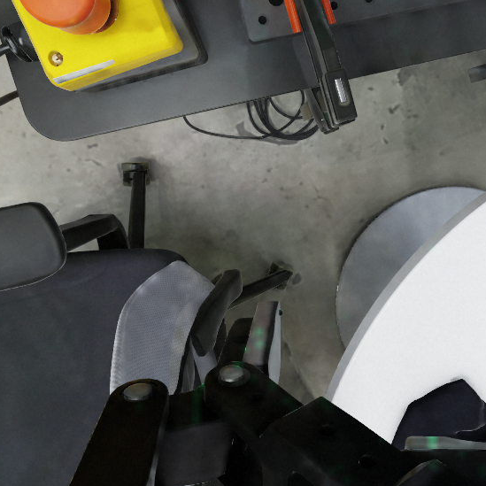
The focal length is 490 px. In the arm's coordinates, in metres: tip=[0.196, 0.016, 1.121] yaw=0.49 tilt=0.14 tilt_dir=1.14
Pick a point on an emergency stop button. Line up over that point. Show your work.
Emergency stop button: pixel (61, 1)
Where the gripper would land: (276, 153)
Gap right in the image: about -0.144 m
Gap up in the image: about 0.121 m
Image right, in the arm's axes = (cos(yaw), sin(yaw)) = (cos(0.49), sin(0.49)) = (0.882, 0.471)
Image up, in the arm's axes = (-sin(yaw), cos(yaw)) = (-0.471, 0.882)
Move = gap right * image right + gap up * image up = -0.144 * (0.882, 0.471) + 0.121 * (-0.471, 0.882) = (-0.184, 0.039) m
Target = tip + move = (0.196, 0.016) + (-0.184, 0.039) = (0.012, 0.055) m
Distance to move = sqrt((-0.184)^2 + 0.039^2) = 0.188 m
Lined up already (within 0.02 m)? 0.188 >= 0.02, so no
